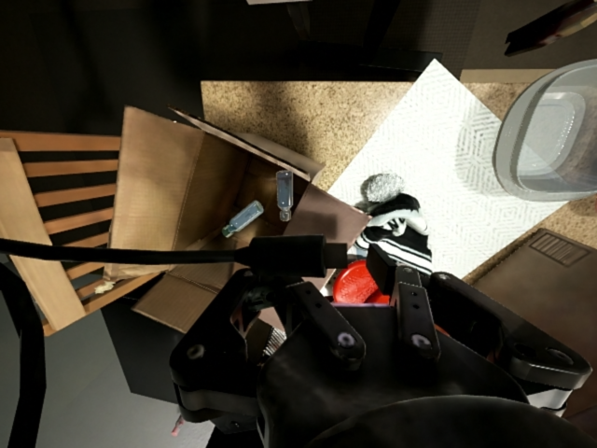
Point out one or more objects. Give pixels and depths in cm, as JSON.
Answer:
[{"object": "wooden chair", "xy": [22, 220], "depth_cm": 42.3}, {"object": "small clear bottle", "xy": [247, 216], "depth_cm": 47.2}]

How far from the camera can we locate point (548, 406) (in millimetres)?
73

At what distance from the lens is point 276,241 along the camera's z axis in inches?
2.79

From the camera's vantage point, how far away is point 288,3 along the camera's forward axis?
0.33 m

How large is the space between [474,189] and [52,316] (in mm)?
956

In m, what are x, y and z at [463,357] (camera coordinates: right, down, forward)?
(0.058, 0.047, 0.074)

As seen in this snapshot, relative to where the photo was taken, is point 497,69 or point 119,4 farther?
point 119,4

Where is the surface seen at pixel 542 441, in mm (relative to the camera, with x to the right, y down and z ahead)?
(37, 33, 31)

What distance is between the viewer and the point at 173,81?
1243mm

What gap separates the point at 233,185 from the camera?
0.45m

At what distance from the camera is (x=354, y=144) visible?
16.34 inches

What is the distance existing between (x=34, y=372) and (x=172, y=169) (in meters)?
0.25

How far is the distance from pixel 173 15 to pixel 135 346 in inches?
64.01

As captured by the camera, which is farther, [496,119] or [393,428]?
[496,119]

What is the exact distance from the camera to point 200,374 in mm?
64

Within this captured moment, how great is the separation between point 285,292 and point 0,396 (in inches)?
70.05

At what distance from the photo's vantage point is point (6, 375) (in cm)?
104.2

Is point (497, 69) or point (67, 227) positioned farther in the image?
point (497, 69)
